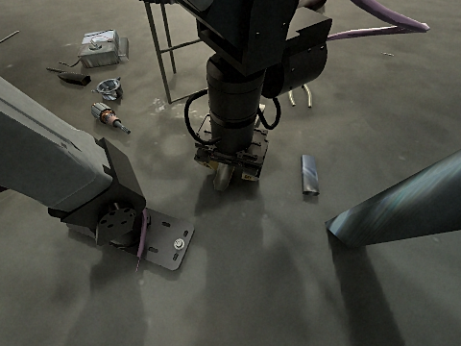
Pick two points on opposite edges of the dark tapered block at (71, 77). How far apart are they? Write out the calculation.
Physical size ≈ 9.6 cm
Edge pixels: (57, 75), (90, 81)
Size in the image = √((90 − 57)² + (81 − 75)²) = 34 px
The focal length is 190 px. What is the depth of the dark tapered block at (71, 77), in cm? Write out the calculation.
Depth = focal length × physical size ÷ size in the image = 190 × 9.6 ÷ 34 = 53.6 cm
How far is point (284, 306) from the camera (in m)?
0.247
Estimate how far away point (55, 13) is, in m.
0.824
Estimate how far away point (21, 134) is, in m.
0.115
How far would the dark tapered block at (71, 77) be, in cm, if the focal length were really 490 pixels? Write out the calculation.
Depth = focal length × physical size ÷ size in the image = 490 × 9.6 ÷ 34 = 138.4 cm
